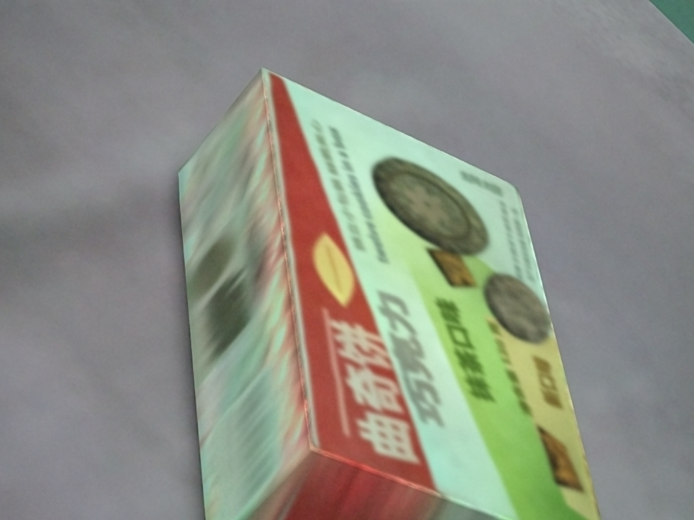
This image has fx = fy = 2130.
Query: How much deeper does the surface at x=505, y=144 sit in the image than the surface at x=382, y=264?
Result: 19.5 centimeters.
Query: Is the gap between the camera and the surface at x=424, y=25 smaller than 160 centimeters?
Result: Yes.
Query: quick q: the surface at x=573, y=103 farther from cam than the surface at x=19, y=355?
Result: Yes.
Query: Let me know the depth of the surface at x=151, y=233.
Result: 63.7 centimeters.
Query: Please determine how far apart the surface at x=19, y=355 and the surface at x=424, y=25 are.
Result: 30.7 centimeters.
